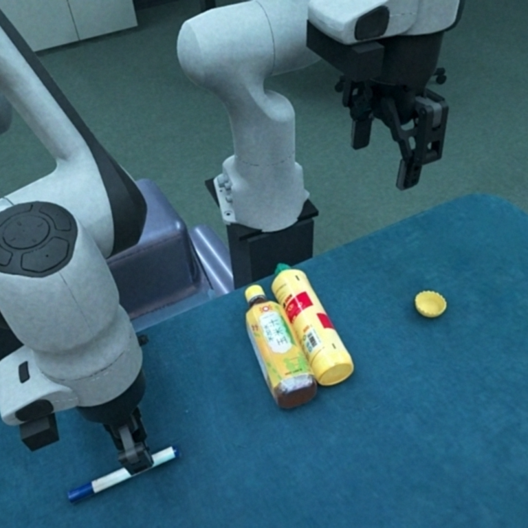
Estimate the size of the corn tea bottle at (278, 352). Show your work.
Actual size ≈ 18.9 cm
Endpoints: (252, 295), (302, 404)
Size in pixels = √((302 − 252)² + (404 − 295)²) = 120 px
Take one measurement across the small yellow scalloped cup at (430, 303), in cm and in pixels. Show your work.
Actual size ≈ 4.8 cm
Endpoints: (415, 303), (446, 303)
Size in pixels = 446 − 415 = 31 px
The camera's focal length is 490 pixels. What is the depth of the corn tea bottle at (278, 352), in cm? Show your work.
Depth = focal length × actual size ÷ size in pixels = 490 × 18.9 ÷ 120 = 77.2 cm
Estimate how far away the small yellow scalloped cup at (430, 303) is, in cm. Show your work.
Depth = focal length × actual size ÷ size in pixels = 490 × 4.8 ÷ 31 = 75.9 cm
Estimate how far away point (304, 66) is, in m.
0.778
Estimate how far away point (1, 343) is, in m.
0.857
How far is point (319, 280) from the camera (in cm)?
85.6
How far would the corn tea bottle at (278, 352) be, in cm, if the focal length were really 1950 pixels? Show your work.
Depth = focal length × actual size ÷ size in pixels = 1950 × 18.9 ÷ 120 = 307.1 cm
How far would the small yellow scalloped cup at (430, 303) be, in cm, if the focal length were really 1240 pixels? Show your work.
Depth = focal length × actual size ÷ size in pixels = 1240 × 4.8 ÷ 31 = 192.0 cm
